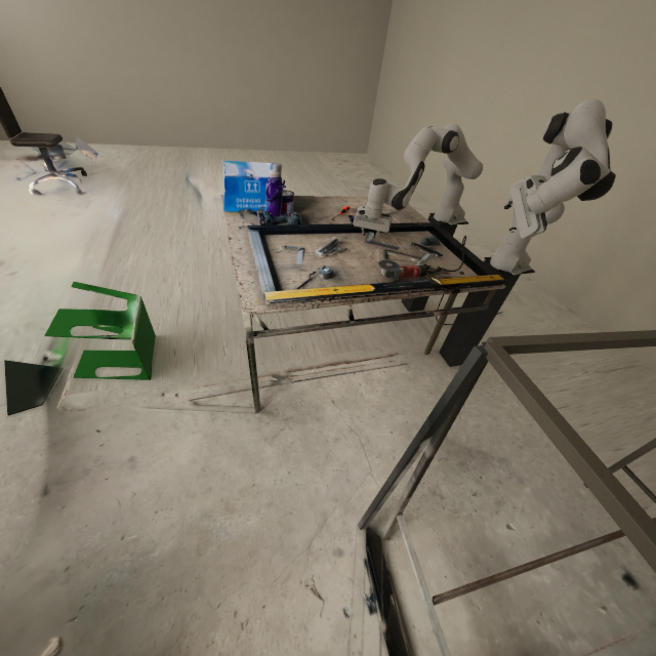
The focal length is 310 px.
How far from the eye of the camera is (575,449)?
0.501m

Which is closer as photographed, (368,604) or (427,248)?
(368,604)

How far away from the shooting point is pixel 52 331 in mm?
1590

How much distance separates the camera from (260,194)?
5.985 feet

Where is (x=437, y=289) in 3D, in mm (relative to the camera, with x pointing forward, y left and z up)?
(1457, -506, 178)

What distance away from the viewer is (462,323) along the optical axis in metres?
1.977

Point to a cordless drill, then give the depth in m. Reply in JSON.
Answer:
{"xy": [267, 217], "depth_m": 1.704}

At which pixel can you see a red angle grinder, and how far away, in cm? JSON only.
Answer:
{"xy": [387, 265], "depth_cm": 143.8}

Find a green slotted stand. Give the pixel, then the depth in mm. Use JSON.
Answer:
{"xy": [138, 320], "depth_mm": 1763}

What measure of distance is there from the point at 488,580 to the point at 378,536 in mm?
432

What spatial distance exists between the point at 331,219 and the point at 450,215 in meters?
0.786

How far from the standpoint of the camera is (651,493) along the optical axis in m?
1.370

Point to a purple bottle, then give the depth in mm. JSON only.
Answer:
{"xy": [273, 193], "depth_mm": 1709}

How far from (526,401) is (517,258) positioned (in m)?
1.291

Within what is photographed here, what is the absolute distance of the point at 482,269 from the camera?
1.610 meters

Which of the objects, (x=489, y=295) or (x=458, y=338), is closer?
(x=489, y=295)

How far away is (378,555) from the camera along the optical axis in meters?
1.301

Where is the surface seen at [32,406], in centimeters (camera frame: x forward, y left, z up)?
(162.7, 153.0, -40.6)

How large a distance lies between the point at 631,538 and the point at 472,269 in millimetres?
1399

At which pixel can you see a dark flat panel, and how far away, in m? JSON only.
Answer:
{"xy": [40, 385], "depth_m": 1.718}

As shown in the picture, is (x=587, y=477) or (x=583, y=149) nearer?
(x=587, y=477)

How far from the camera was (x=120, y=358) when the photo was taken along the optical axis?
1.916 m
